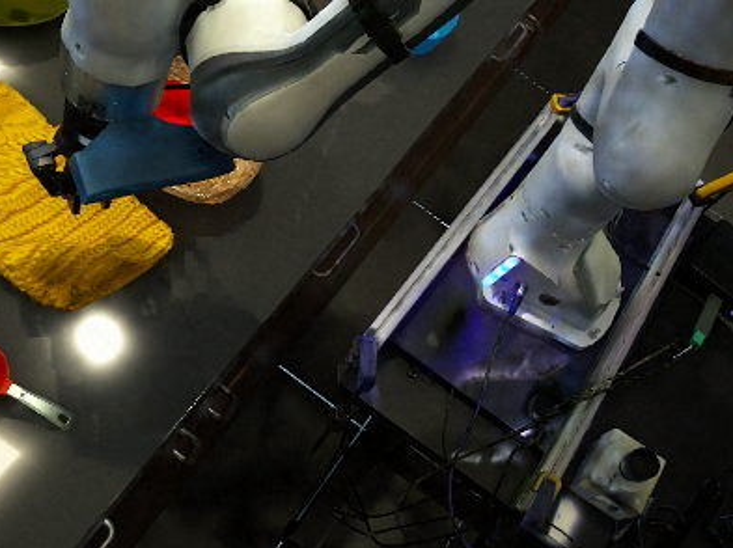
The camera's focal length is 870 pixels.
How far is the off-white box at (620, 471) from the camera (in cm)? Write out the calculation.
Physical size ≈ 9.3 cm
Edges: (598, 506), (640, 443)
Size in pixels = √((640 − 598)² + (506 − 443)²) = 76 px
Depth = focal length × physical size / size in pixels = 870 × 9.3 / 76 = 106.5 cm
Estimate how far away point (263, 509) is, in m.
1.831
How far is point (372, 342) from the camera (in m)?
1.040
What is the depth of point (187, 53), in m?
0.652
